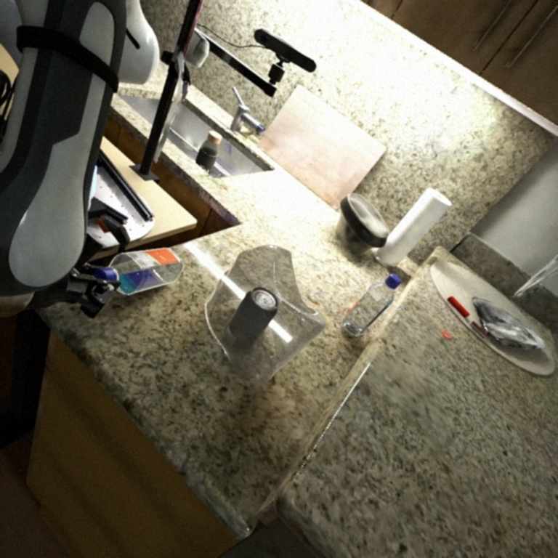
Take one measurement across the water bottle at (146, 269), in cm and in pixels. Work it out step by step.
Physical size ≈ 6.9 cm
Endpoints: (141, 250), (151, 288)
Size in pixels = √((151 - 141)² + (288 - 250)²) = 39 px
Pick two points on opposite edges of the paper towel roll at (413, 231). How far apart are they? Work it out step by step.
Physical size ≈ 8.8 cm
Endpoints: (401, 221), (421, 238)
Size in pixels = √((421 - 401)² + (238 - 221)²) = 26 px
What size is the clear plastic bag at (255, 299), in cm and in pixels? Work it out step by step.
Physical size ≈ 19.7 cm
Endpoints: (235, 260), (287, 362)
Size in pixels = √((287 - 235)² + (362 - 260)²) = 114 px
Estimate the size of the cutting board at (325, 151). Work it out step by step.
Physical size ≈ 45.7 cm
Endpoints: (278, 113), (361, 180)
Size in pixels = √((361 - 278)² + (180 - 113)²) = 107 px
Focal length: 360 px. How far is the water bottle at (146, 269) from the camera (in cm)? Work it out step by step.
Distance from the camera = focal length × physical size / size in pixels = 360 × 6.9 / 39 = 63.7 cm
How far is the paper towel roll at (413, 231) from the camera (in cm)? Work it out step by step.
Distance from the camera = focal length × physical size / size in pixels = 360 × 8.8 / 26 = 121.8 cm
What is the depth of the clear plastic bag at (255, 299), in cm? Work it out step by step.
Distance from the camera = focal length × physical size / size in pixels = 360 × 19.7 / 114 = 62.2 cm
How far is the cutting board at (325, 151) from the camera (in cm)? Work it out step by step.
Distance from the camera = focal length × physical size / size in pixels = 360 × 45.7 / 107 = 153.8 cm
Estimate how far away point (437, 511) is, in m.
0.491
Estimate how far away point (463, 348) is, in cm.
86.6
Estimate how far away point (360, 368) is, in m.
0.642
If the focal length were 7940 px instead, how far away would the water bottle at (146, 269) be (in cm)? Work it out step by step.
Distance from the camera = focal length × physical size / size in pixels = 7940 × 6.9 / 39 = 1404.8 cm
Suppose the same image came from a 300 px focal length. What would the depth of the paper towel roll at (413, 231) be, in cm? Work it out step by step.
Distance from the camera = focal length × physical size / size in pixels = 300 × 8.8 / 26 = 101.5 cm
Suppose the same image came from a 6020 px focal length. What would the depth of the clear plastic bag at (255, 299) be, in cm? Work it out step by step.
Distance from the camera = focal length × physical size / size in pixels = 6020 × 19.7 / 114 = 1040.3 cm
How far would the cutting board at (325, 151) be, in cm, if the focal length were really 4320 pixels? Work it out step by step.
Distance from the camera = focal length × physical size / size in pixels = 4320 × 45.7 / 107 = 1845.1 cm
